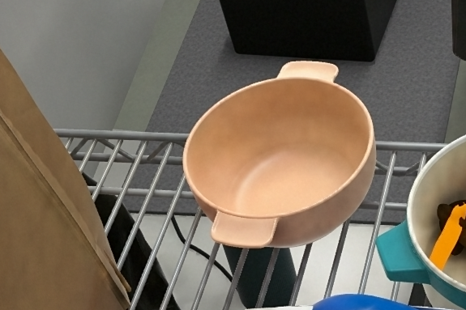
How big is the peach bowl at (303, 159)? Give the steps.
Actual size ≈ 12.1 cm
Edges: (200, 207), (369, 115)
Size in the image = √((369 − 200)² + (207 − 115)²) = 192 px
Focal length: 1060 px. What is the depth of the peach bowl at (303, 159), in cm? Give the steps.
Depth = focal length × actual size ÷ size in the image = 1060 × 12.1 ÷ 192 = 66.8 cm
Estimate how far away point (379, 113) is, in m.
1.769
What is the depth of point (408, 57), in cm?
185.3
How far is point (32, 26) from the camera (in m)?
1.614
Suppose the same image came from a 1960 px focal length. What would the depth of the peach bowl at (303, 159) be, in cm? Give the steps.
Depth = focal length × actual size ÷ size in the image = 1960 × 12.1 ÷ 192 = 123.5 cm
